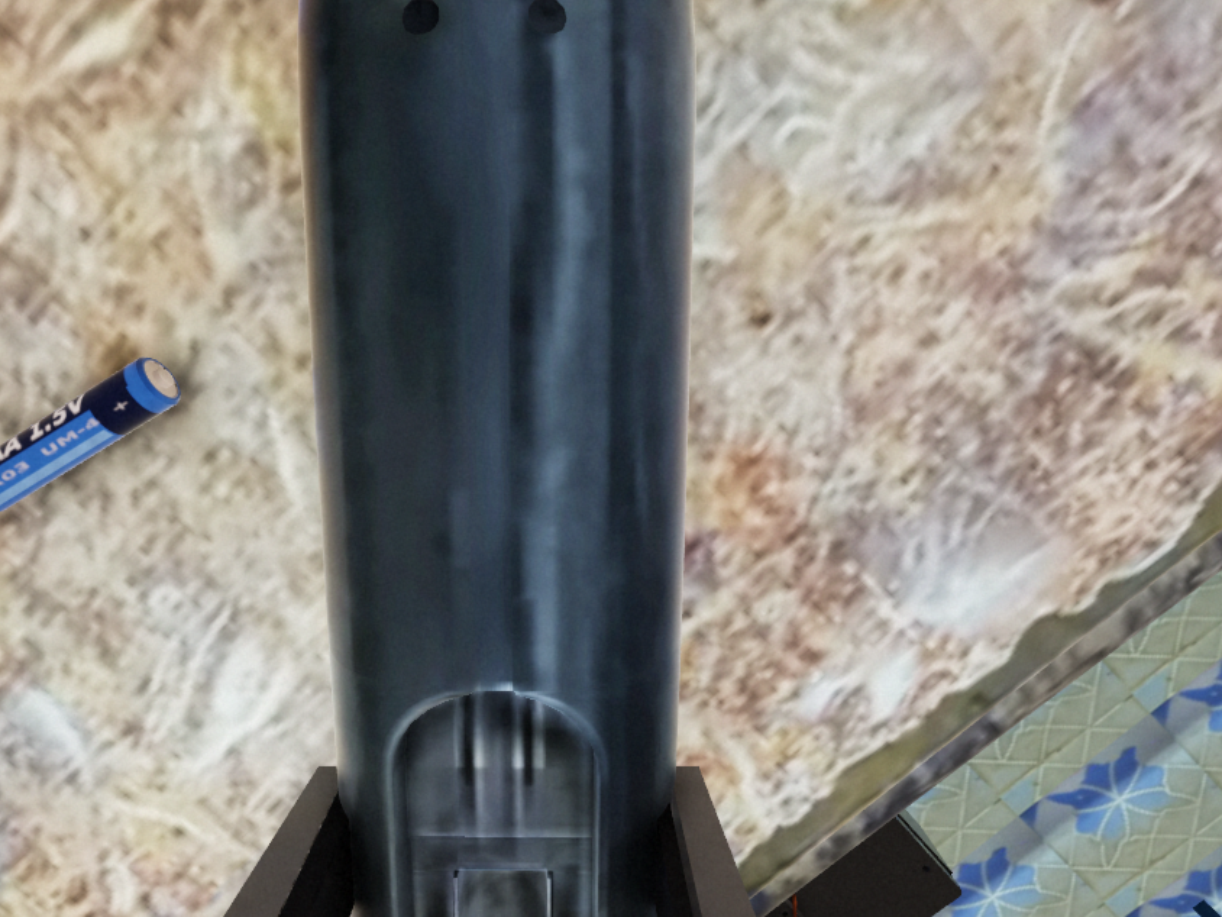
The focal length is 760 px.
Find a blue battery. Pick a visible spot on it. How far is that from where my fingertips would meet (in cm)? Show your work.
Where the fingertips would meet: pixel (508, 813), depth ≈ 10.5 cm
Blue battery: pixel (55, 448), depth ≈ 13.7 cm
Ahead = object depth - fingertip depth = 13.7 - 10.5 = 3.2 cm
Right of the fingertips ≈ -8.4 cm
Down from the fingertips ≈ -5.0 cm
Distance = sqrt(ahead^2 + right^2 + down^2) = sqrt(3.2^2 + (-8.4)^2 + (-5.0)^2) = 10.3 cm
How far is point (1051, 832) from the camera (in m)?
1.337
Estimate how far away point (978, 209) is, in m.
0.140
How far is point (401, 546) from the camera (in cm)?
8.2
